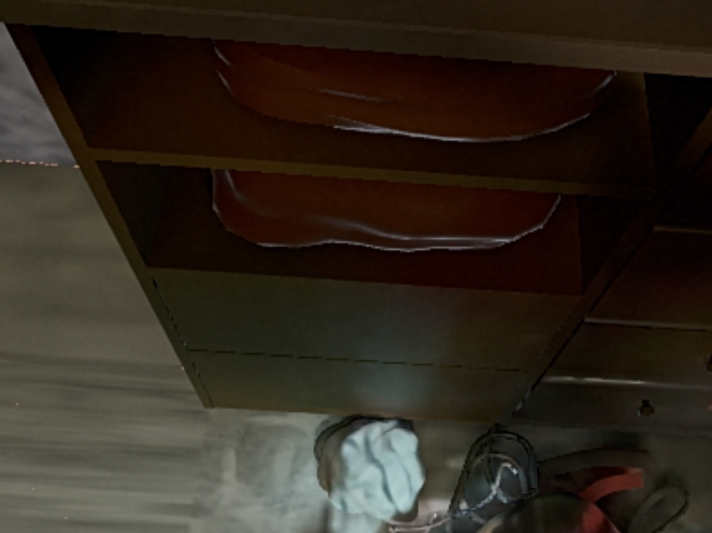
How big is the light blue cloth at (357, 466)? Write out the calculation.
True size: about 18.2 cm
Opposite edges: (317, 461), (425, 475)
Size in pixels = sqrt((425 - 317)^2 + (475 - 461)^2) = 109 px
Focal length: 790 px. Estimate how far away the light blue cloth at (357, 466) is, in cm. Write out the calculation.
Distance from the camera = focal length * true size / size in pixels = 790 * 18.2 / 109 = 131.9 cm
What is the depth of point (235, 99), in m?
0.71
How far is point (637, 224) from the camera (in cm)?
76.2
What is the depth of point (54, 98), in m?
0.62
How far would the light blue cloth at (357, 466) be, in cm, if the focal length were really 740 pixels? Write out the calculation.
Distance from the camera = focal length * true size / size in pixels = 740 * 18.2 / 109 = 123.6 cm
